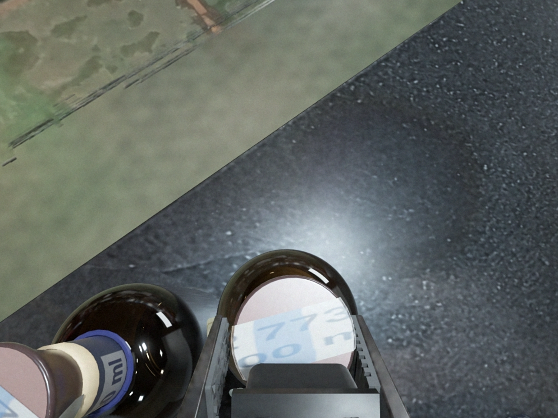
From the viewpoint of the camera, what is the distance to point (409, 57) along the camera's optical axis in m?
0.429

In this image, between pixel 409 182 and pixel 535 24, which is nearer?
pixel 409 182

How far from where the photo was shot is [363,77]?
1.380 ft

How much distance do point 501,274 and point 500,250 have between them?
2.7cm

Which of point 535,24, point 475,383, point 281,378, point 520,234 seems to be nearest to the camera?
point 281,378

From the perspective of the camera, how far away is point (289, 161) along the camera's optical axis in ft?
1.270

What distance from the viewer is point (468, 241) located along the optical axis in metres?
0.359

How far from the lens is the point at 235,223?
14.40 inches

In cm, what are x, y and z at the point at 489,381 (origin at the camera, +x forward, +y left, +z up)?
(31.8, -21.5, -17.6)

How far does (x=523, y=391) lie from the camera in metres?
0.316

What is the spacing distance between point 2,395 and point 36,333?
295 mm

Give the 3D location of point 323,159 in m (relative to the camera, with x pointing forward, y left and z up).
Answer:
(0.388, -0.055, 0.061)

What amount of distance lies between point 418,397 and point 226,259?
0.244 metres

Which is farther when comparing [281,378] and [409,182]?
[409,182]

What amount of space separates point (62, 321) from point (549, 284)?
53.2cm

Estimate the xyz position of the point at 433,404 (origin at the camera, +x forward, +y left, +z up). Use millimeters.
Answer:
(313, -155, -196)

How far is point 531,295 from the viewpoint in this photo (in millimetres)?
342

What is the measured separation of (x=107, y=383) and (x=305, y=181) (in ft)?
0.936

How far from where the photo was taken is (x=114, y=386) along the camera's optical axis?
0.489ft

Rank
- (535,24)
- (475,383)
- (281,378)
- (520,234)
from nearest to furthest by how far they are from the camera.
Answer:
(281,378) < (475,383) < (520,234) < (535,24)

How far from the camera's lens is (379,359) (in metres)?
0.121

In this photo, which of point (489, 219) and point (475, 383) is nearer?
point (475, 383)
